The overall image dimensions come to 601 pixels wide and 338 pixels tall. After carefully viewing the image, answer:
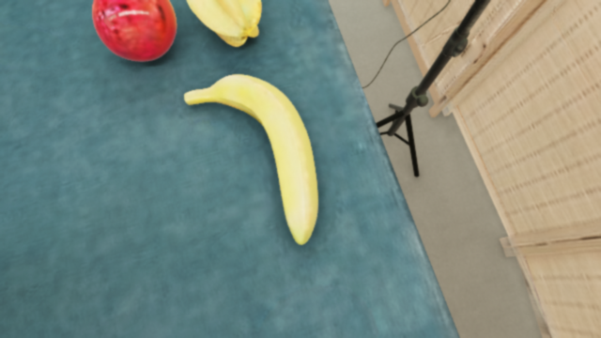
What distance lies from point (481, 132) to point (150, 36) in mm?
982

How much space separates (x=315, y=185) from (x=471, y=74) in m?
0.819

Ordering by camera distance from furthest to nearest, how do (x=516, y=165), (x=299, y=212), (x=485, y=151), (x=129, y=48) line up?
(x=485, y=151), (x=516, y=165), (x=129, y=48), (x=299, y=212)

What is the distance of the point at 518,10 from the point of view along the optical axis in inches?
29.51

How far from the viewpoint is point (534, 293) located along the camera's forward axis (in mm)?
941

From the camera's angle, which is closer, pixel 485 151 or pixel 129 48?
pixel 129 48

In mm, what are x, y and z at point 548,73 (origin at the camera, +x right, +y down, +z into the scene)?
(560, -215, 765)

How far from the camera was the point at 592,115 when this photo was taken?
0.693 meters

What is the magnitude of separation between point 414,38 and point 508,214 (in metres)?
0.646

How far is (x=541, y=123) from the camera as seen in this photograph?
32.04 inches

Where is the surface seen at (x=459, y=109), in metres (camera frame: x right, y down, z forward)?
(0.514, -0.193, 1.095)

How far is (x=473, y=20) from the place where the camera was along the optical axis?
1.751 feet

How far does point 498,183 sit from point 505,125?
18.4 centimetres

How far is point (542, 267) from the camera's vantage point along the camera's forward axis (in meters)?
0.908

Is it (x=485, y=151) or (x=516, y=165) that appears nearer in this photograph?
(x=516, y=165)

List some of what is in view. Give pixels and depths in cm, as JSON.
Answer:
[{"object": "yellow banana", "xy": [299, 174], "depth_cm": 30.6}, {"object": "lamp stand", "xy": [475, 12], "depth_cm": 51.9}]

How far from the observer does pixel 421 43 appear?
114.0cm

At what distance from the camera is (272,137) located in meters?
0.321
